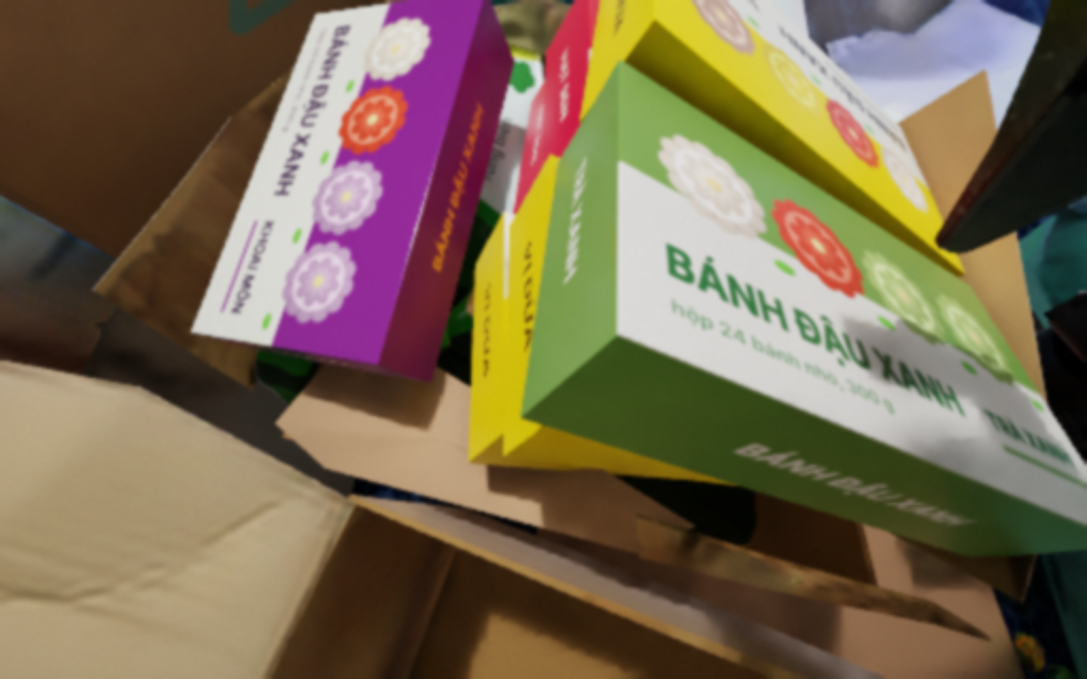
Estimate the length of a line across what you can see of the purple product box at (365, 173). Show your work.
True span ≈ 14.2 cm
Edges: (263, 147), (477, 202)
Span in the image = √((477 - 263)² + (202 - 147)²) = 221 px
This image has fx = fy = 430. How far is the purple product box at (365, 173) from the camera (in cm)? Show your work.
Depth = focal length · true span / span in the image = 430 · 14.2 / 221 = 27.6 cm
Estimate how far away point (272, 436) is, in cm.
53.4
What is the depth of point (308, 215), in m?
0.249
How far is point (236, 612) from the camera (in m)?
0.166
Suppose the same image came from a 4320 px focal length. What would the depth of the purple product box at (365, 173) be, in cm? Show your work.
Depth = focal length · true span / span in the image = 4320 · 14.2 / 221 = 277.6 cm
